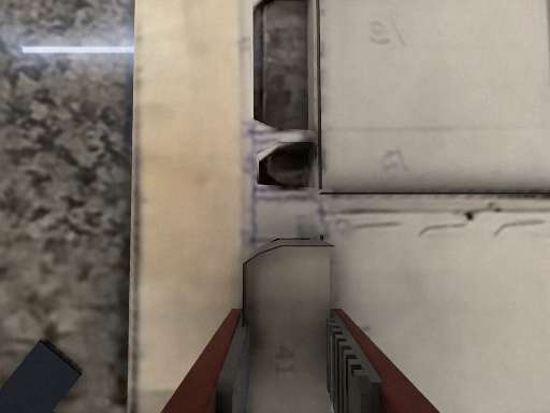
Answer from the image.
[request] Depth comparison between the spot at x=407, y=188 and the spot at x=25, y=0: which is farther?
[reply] The spot at x=25, y=0.
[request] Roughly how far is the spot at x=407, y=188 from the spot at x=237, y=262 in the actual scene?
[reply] 7.3 centimeters.
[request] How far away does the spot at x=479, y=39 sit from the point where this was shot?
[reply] 11.1 centimeters.
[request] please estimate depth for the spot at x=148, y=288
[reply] 10.5 centimeters.
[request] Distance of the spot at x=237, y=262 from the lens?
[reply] 10.6 centimeters.
